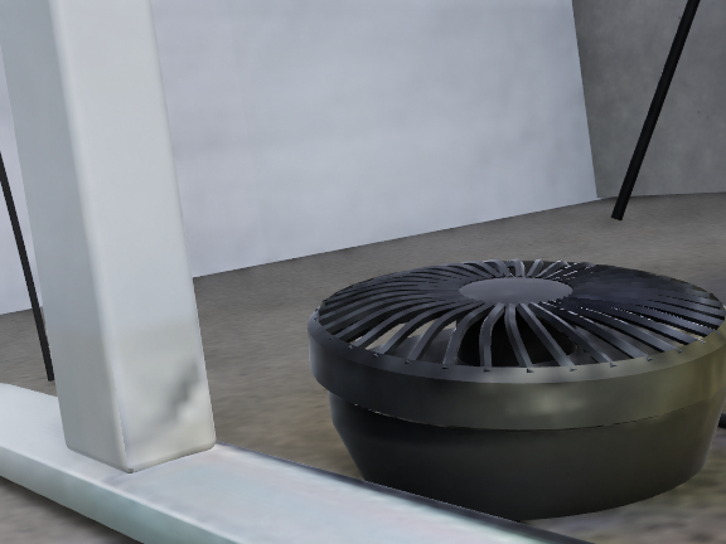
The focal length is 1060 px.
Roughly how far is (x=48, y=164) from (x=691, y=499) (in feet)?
1.077

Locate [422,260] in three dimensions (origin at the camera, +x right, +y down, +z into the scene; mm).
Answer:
(85, -17, 1500)

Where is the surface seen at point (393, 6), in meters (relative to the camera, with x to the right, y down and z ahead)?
(0.055, -0.476, 1.899)

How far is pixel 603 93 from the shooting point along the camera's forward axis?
213.1cm

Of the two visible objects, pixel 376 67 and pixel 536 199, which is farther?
pixel 536 199

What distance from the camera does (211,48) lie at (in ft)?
5.549

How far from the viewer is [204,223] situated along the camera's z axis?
168.1 centimetres

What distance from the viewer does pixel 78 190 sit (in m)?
0.476

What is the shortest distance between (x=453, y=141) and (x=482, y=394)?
1574 mm

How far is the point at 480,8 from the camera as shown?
6.617 feet

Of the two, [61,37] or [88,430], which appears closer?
[61,37]

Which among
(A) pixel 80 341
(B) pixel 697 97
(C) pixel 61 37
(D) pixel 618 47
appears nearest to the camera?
(C) pixel 61 37

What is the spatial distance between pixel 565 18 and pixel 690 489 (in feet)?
5.918

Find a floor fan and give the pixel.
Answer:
(551, 372)

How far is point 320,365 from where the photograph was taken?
1.622 ft

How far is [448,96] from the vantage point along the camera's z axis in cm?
196.8

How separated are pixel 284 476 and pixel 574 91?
182.1cm

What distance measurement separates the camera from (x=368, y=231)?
1.862 m
